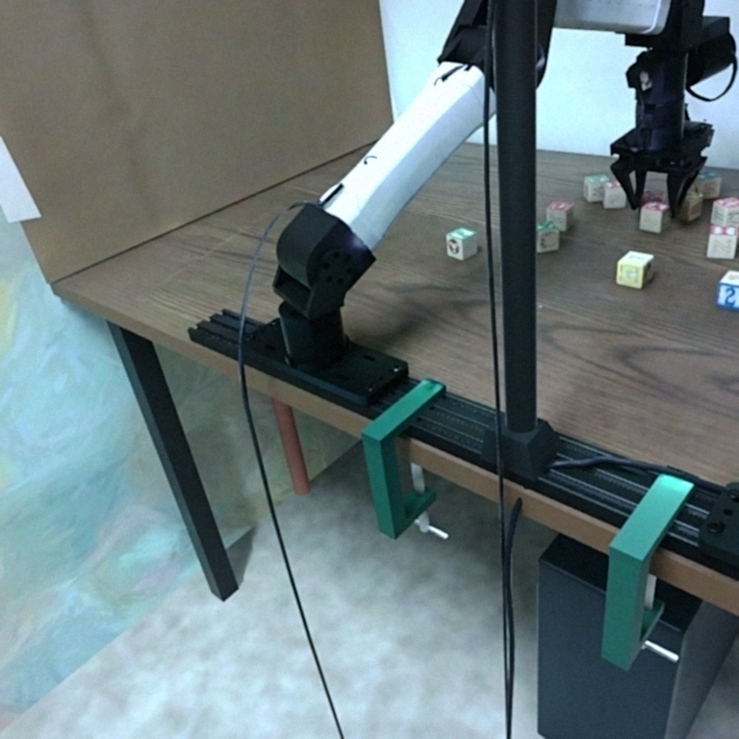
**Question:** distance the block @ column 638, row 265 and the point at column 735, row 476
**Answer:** About 32.9 cm apart.

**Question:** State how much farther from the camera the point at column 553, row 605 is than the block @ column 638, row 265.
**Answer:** I'd say 12.5 cm.

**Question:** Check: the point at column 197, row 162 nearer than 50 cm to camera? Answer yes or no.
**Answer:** No.

